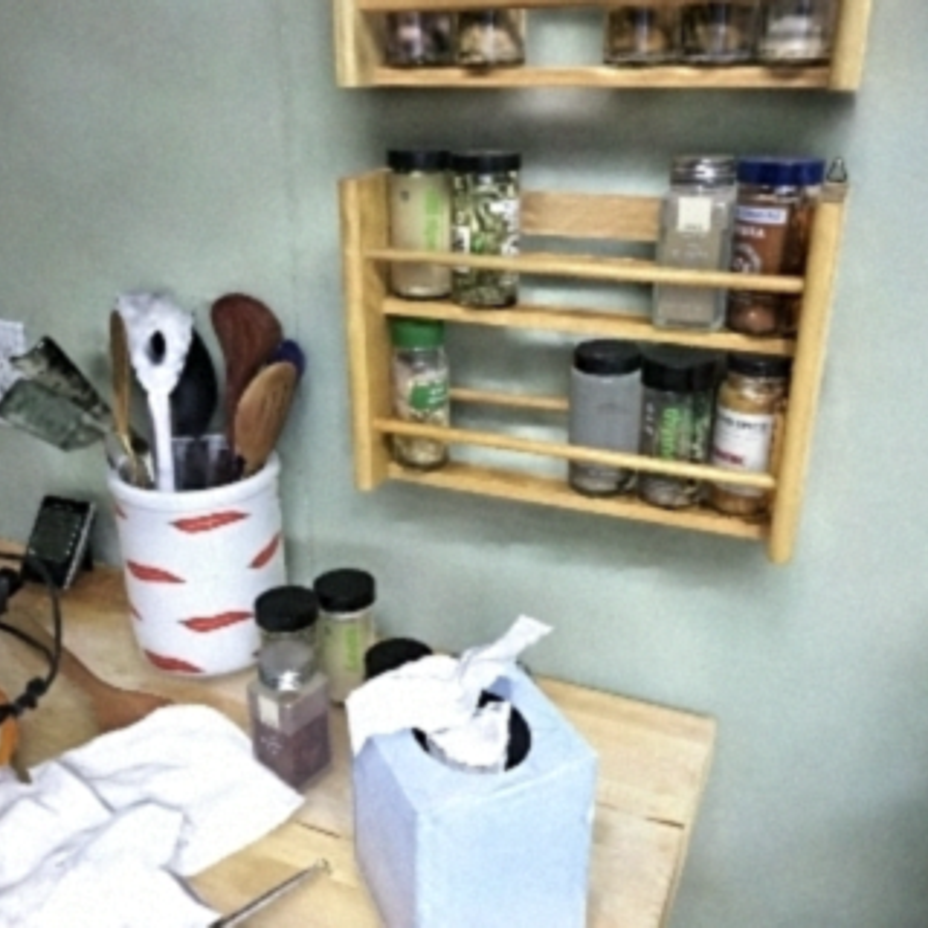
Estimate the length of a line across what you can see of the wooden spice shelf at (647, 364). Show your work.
True size ≈ 32.3 cm
Edges: (348, 372), (823, 360)
Size in pixels = √((823 - 348)² + (372 - 360)²) = 475 px
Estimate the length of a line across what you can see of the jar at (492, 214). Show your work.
True size ≈ 4.7 cm
Edges: (450, 214), (519, 214)
Size in pixels = 519 - 450 = 69 px
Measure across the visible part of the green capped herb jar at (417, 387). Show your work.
True size ≈ 4.3 cm
Edges: (392, 387), (449, 387)
Size in pixels = 449 - 392 = 57 px
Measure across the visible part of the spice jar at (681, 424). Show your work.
True size ≈ 4.6 cm
Edges: (641, 421), (710, 427)
Size in pixels = √((710 - 641)² + (427 - 421)²) = 69 px
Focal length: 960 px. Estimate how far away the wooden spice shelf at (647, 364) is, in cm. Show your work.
Distance = focal length · true size / size in pixels = 960 · 32.3 / 475 = 65.3 cm
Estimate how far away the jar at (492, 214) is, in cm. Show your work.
Distance = focal length · true size / size in pixels = 960 · 4.7 / 69 = 65.4 cm
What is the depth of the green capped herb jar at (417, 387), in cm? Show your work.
Distance = focal length · true size / size in pixels = 960 · 4.3 / 57 = 72.4 cm
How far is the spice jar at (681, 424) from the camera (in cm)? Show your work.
Distance = focal length · true size / size in pixels = 960 · 4.6 / 69 = 64.0 cm
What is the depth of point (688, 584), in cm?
76.4
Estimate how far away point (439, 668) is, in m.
0.606
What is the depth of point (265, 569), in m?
0.826
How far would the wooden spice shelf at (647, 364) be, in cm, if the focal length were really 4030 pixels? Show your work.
Distance = focal length · true size / size in pixels = 4030 · 32.3 / 475 = 274.0 cm
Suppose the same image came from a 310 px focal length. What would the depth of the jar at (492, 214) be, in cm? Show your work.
Distance = focal length · true size / size in pixels = 310 · 4.7 / 69 = 21.1 cm
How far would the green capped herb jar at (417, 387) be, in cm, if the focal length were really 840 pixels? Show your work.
Distance = focal length · true size / size in pixels = 840 · 4.3 / 57 = 63.4 cm
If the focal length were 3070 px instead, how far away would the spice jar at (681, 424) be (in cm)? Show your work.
Distance = focal length · true size / size in pixels = 3070 · 4.6 / 69 = 204.7 cm
